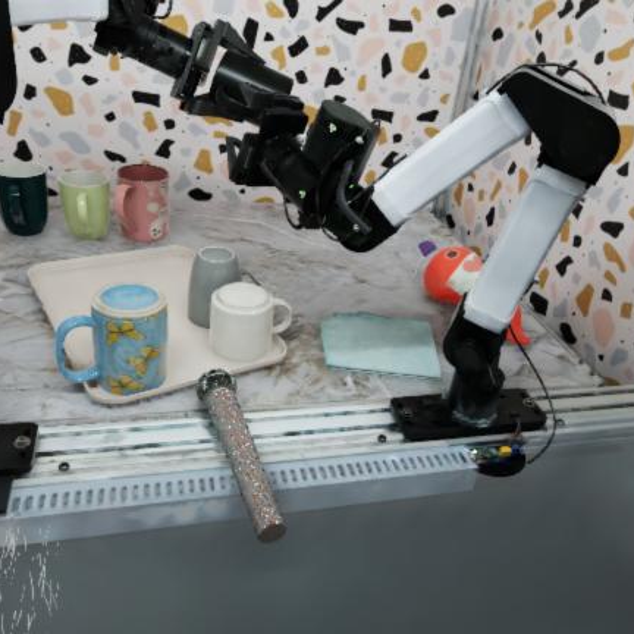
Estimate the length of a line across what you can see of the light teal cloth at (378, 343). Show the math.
True size ≈ 16.9 cm
Opposite edges: (321, 337), (435, 350)
Apparent size = sqrt((435 - 321)^2 + (350 - 337)^2) = 115 px
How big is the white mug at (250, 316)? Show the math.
True size ≈ 10.7 cm
Opposite edges: (250, 283), (250, 360)
Apparent size = 360 - 283 = 77 px
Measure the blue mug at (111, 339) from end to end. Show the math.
True size ≈ 12.5 cm
Opposite edges: (54, 339), (168, 339)
Apparent size = 168 - 54 = 114 px
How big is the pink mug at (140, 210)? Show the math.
True size ≈ 14.3 cm
Opposite edges: (140, 164), (140, 242)
Apparent size = 242 - 164 = 78 px
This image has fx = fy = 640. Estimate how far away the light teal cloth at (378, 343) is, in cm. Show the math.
Depth = focal length * true size / apparent size = 640 * 16.9 / 115 = 94.1 cm
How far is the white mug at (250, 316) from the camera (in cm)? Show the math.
Depth = focal length * true size / apparent size = 640 * 10.7 / 77 = 88.9 cm
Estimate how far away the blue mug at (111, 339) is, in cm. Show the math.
Depth = focal length * true size / apparent size = 640 * 12.5 / 114 = 70.2 cm
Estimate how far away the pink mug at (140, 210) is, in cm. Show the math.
Depth = focal length * true size / apparent size = 640 * 14.3 / 78 = 117.3 cm
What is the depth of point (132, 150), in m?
1.31
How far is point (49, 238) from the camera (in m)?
1.11
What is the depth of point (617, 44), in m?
1.03
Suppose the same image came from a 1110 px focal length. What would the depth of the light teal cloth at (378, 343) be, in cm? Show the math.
Depth = focal length * true size / apparent size = 1110 * 16.9 / 115 = 163.1 cm
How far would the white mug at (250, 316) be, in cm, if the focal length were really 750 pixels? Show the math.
Depth = focal length * true size / apparent size = 750 * 10.7 / 77 = 104.2 cm
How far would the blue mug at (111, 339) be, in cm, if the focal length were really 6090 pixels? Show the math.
Depth = focal length * true size / apparent size = 6090 * 12.5 / 114 = 667.8 cm
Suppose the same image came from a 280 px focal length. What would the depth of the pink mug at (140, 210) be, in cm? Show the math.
Depth = focal length * true size / apparent size = 280 * 14.3 / 78 = 51.3 cm
